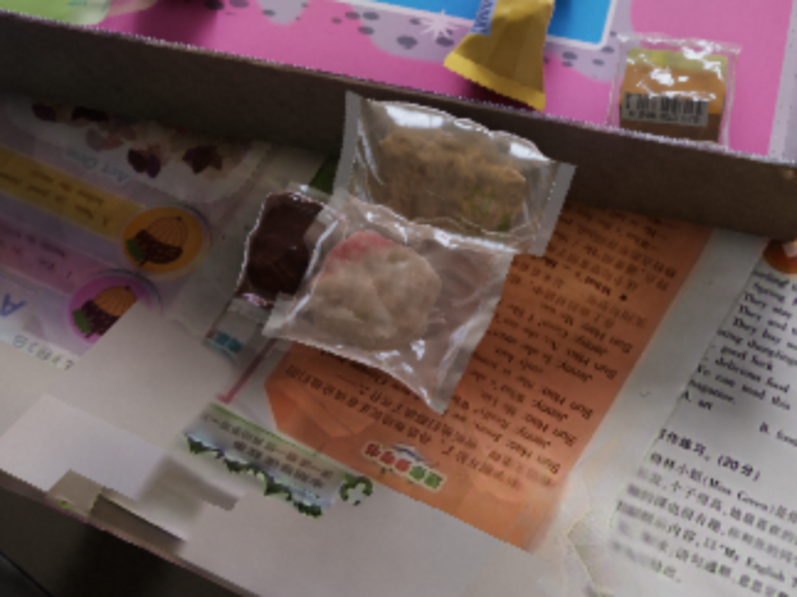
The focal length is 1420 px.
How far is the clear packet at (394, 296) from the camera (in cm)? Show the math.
Physical size ≈ 5.7 cm
Edge pixels: (311, 260), (481, 335)
Apparent size = √((481 - 311)² + (335 - 260)²) = 186 px
Depth = focal length · physical size / apparent size = 1420 · 5.7 / 186 = 43.5 cm
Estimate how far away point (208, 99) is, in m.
0.466
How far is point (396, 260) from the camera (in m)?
0.428
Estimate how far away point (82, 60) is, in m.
0.460
